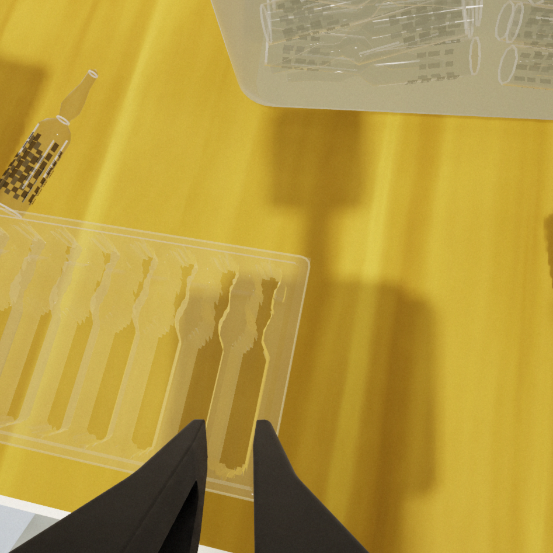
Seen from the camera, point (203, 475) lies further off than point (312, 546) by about 5 cm.
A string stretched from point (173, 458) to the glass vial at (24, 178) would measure 18 cm.
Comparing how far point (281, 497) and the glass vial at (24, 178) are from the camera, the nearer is point (281, 497).
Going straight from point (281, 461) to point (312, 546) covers 3 cm.
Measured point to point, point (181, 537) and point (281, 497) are 4 cm apart.
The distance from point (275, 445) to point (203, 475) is 3 cm.
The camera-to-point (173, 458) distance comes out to 10 cm.
